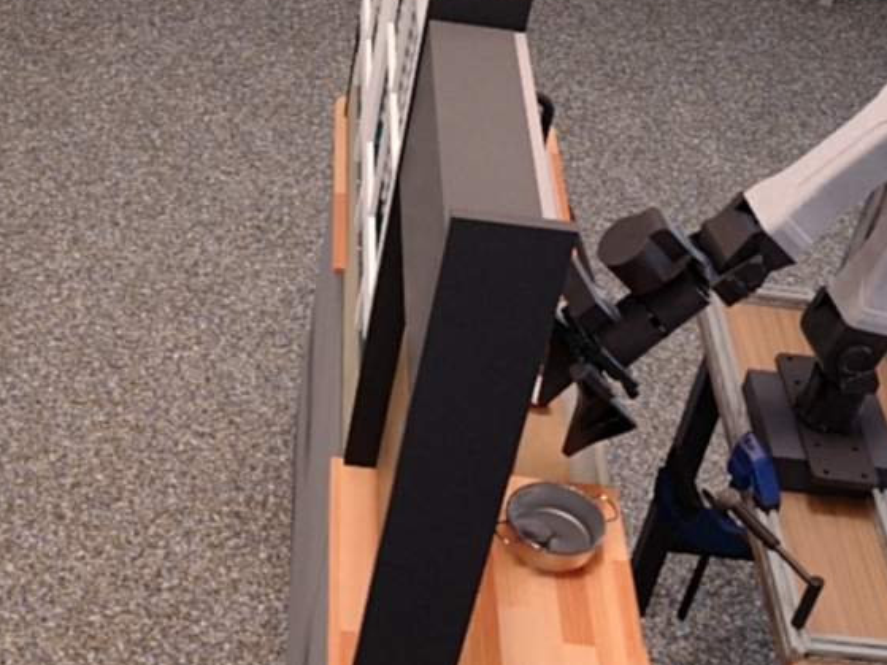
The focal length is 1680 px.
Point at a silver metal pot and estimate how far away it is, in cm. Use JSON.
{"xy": [562, 538], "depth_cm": 161.9}
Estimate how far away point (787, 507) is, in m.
1.71
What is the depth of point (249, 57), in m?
3.31
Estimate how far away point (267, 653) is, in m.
2.15
